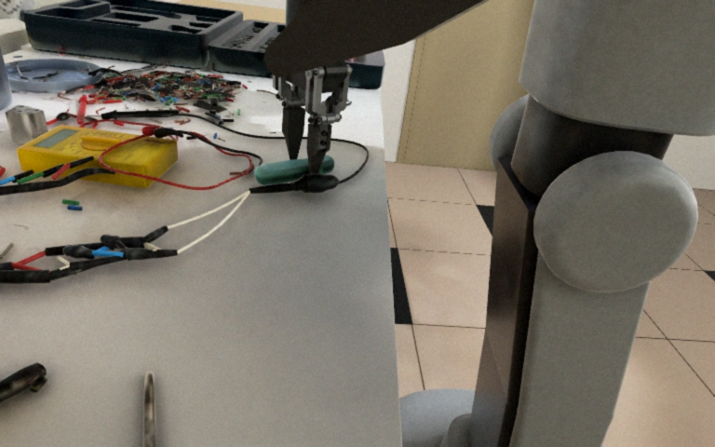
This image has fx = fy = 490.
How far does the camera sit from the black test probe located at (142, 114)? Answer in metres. 0.64 m
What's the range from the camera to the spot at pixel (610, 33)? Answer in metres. 0.41 m
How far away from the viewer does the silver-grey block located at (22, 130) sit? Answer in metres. 0.53 m
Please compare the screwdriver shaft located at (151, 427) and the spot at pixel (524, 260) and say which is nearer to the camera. the screwdriver shaft located at (151, 427)
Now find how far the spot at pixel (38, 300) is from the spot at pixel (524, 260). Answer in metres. 0.45 m
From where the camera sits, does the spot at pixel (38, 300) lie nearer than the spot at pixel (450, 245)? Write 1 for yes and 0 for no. 1
